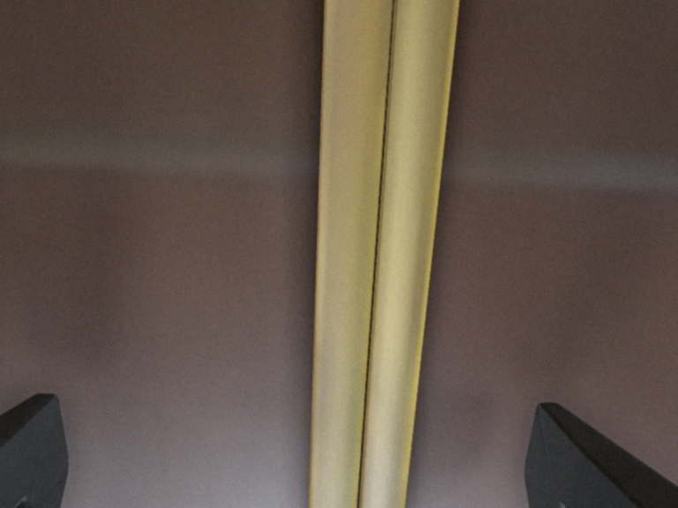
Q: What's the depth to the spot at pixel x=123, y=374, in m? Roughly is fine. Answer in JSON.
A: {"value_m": 0.12}
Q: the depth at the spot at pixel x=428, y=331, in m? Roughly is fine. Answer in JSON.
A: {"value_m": 0.12}
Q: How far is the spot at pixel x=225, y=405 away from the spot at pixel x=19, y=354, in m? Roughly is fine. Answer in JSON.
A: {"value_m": 0.03}
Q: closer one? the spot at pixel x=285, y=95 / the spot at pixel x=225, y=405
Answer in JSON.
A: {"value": "spot at pixel x=285, y=95"}
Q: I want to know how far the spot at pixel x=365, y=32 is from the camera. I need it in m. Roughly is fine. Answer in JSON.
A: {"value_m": 0.09}
